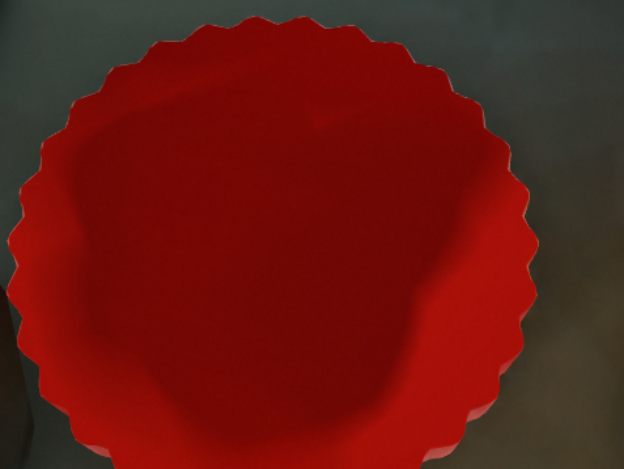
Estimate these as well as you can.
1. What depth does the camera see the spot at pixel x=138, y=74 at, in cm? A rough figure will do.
~9 cm.
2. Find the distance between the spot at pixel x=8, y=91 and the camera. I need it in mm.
~156 mm.
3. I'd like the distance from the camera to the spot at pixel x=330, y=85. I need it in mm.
~91 mm.
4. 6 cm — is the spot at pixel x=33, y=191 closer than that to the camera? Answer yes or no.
No.
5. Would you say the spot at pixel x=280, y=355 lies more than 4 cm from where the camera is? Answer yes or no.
Yes.
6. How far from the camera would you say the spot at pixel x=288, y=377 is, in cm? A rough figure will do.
~8 cm.
